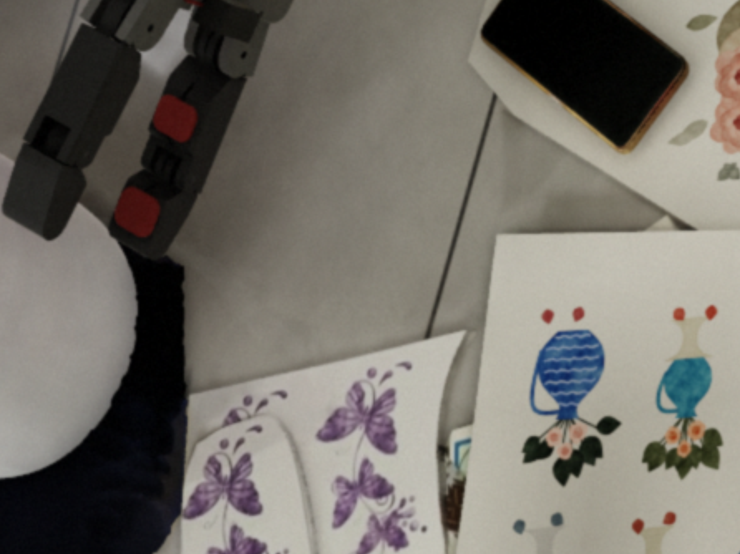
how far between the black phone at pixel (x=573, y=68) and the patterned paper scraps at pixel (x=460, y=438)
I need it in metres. 0.27 m
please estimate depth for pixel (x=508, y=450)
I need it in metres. 2.56 m
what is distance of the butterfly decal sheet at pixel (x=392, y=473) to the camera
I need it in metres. 2.61 m
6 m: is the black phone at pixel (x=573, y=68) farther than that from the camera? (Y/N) N
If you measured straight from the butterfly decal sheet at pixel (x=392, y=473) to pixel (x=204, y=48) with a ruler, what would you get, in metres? 0.32 m
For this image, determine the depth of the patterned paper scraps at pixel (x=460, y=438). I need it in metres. 2.59 m
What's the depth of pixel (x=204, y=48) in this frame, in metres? 2.66 m
